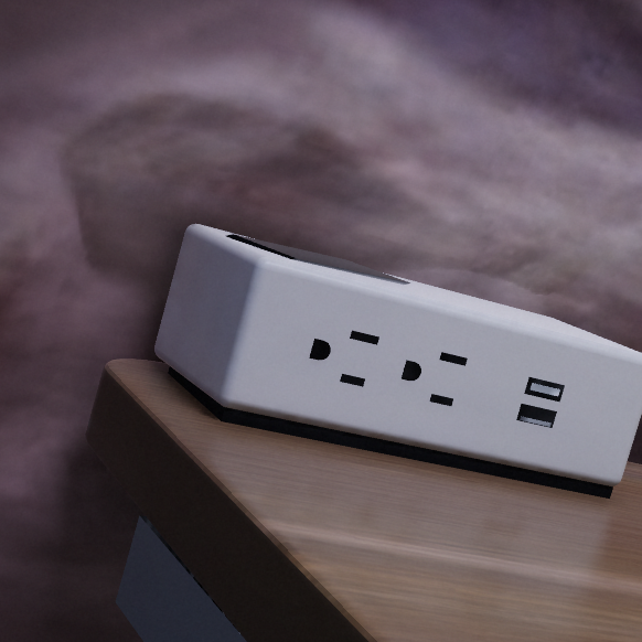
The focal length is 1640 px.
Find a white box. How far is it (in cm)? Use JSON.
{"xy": [275, 350], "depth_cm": 46.1}
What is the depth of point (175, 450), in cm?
42.2
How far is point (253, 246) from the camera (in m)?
0.481
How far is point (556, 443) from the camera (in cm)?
51.3
